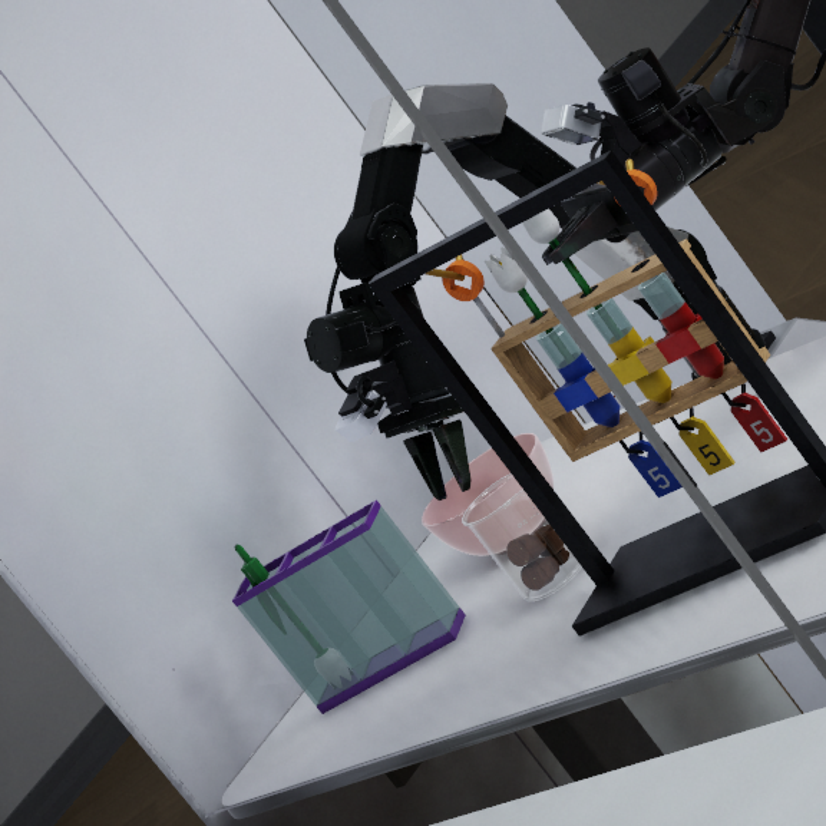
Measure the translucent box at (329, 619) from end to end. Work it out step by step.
Actual span: about 17.8 cm
Opposite edges: (274, 653), (425, 563)
Span in pixels = sqrt((425 - 274)^2 + (653 - 563)^2) = 176 px
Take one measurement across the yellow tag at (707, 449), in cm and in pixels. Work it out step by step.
Actual span: about 5.9 cm
Opposite edges: (685, 419), (722, 469)
Span in pixels = sqrt((722 - 685)^2 + (469 - 419)^2) = 62 px
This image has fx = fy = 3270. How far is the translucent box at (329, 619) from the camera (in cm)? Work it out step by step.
Depth = focal length * actual span / span in pixels = 3270 * 17.8 / 176 = 330.7 cm
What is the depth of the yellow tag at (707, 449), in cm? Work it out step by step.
Depth = focal length * actual span / span in pixels = 3270 * 5.9 / 62 = 311.2 cm
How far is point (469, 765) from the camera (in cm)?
350.5
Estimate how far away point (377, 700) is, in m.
3.20
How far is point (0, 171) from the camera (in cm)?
329.5
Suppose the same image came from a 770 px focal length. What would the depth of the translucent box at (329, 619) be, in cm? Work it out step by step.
Depth = focal length * actual span / span in pixels = 770 * 17.8 / 176 = 77.9 cm
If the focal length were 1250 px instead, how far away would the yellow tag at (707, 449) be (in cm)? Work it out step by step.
Depth = focal length * actual span / span in pixels = 1250 * 5.9 / 62 = 119.0 cm
